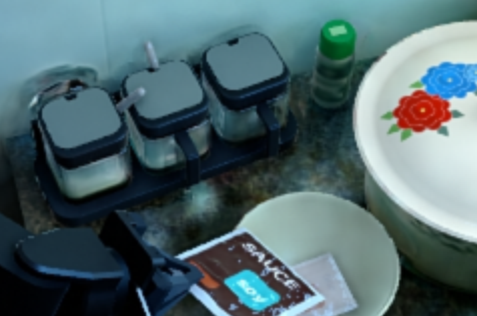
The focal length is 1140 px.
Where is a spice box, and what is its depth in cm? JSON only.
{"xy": [259, 81], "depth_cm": 114.5}
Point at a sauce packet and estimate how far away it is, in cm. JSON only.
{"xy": [245, 267], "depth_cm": 101.2}
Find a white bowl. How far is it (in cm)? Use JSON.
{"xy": [321, 223], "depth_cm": 111.2}
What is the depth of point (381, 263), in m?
1.08
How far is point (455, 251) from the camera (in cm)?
104.5
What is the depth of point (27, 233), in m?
0.87
